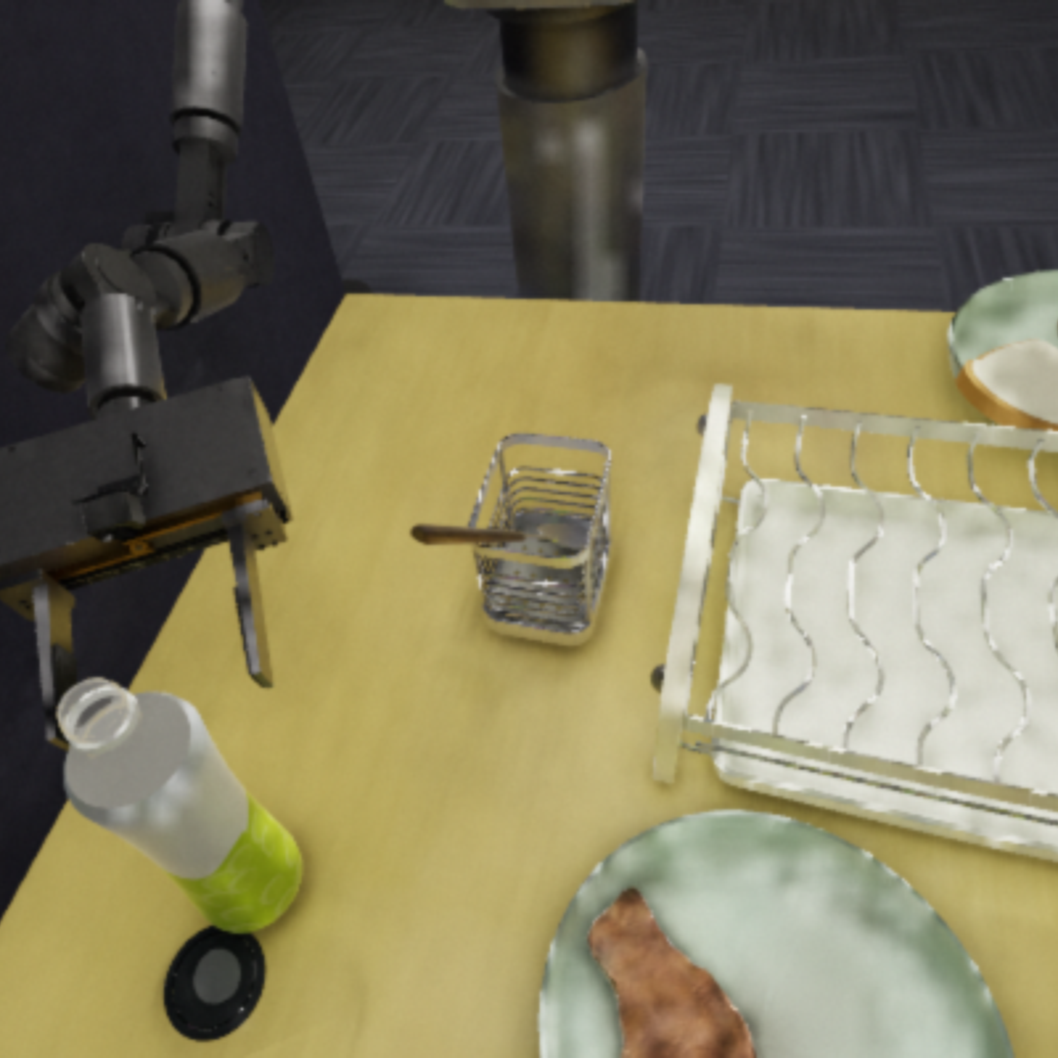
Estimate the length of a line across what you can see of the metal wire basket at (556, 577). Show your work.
Real span ≈ 13.9 cm
Opposite edges: (539, 433), (539, 639)
Apparent span = 639 - 433 = 206 px
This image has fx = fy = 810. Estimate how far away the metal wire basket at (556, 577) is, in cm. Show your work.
Distance = focal length · real span / apparent span = 810 · 13.9 / 206 = 54.7 cm
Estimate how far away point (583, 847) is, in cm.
47.3
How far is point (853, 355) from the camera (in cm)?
69.8
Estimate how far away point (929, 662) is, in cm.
50.6
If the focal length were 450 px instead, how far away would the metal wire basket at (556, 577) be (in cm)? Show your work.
Distance = focal length · real span / apparent span = 450 · 13.9 / 206 = 30.4 cm
